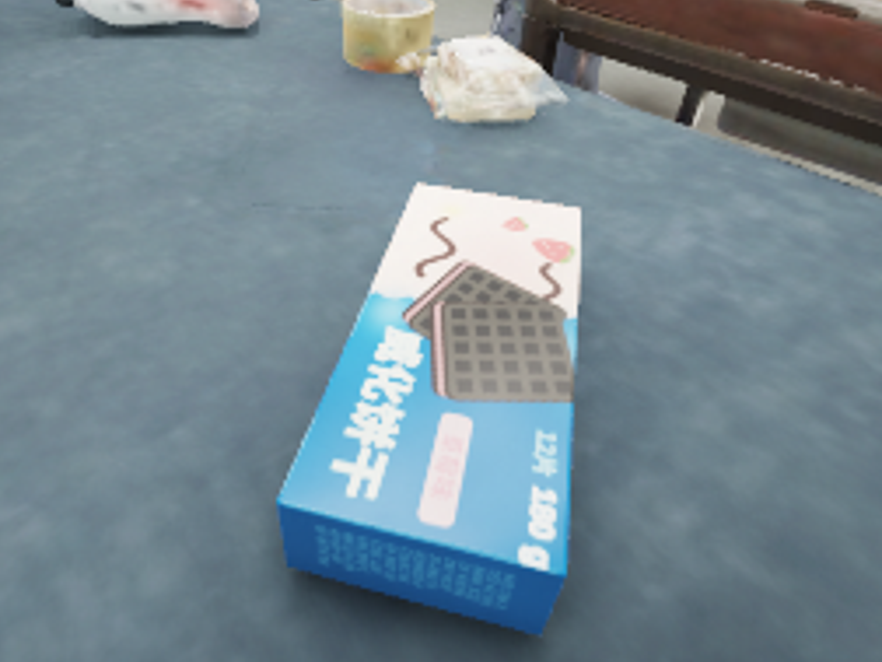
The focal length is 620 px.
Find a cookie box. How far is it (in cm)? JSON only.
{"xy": [397, 443], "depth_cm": 22.4}
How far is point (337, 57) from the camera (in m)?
0.638
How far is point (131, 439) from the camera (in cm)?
27.4
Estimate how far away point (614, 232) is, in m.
0.412
